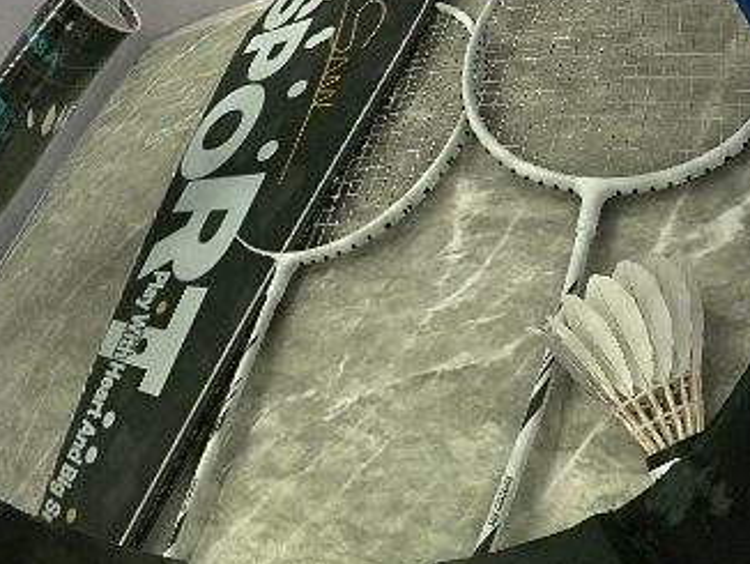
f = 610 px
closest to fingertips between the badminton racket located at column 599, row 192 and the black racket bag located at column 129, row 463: the badminton racket
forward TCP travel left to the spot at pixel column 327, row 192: 11.5 inches
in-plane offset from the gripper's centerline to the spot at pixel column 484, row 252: 3.5 inches right; 0.4 inches up
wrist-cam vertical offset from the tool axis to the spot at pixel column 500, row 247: 0.5 inches up
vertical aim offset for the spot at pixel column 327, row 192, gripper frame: 1.3 inches up
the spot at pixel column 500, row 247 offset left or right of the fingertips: 3.8 inches right
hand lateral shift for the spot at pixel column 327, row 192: 0.5 inches right
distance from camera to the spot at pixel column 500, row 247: 11.6 inches
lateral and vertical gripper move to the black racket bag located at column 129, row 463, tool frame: 4.2 inches left; 4.8 inches down
